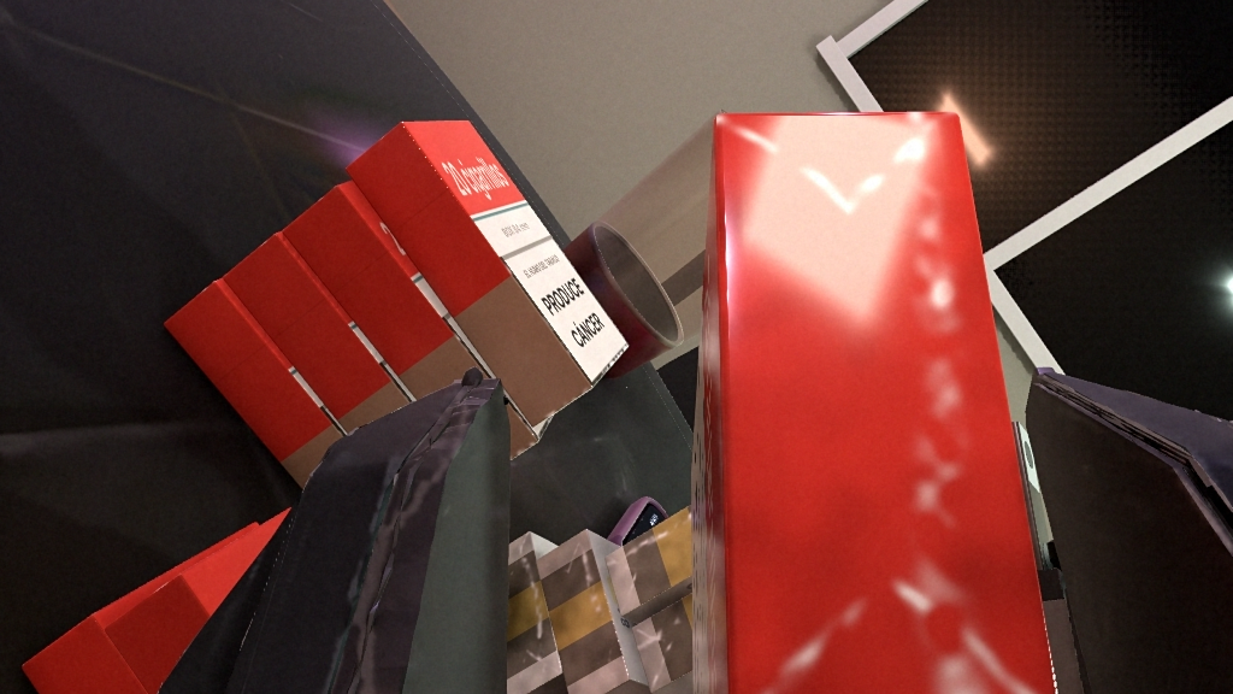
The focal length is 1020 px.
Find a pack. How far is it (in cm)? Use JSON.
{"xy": [597, 624], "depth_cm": 32.3}
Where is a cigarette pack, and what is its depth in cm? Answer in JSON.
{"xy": [866, 531], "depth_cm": 7.6}
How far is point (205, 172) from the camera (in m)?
0.361
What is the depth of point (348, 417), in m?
0.297
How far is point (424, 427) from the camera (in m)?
0.086
